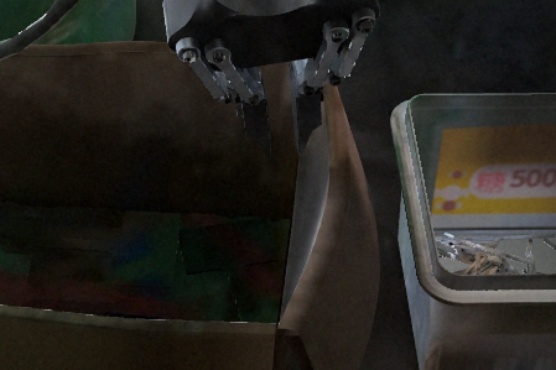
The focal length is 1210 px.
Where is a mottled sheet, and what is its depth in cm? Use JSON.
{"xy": [146, 251], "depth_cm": 80.0}
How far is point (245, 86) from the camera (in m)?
0.55
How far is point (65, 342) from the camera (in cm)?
60.9
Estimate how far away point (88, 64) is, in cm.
74.6
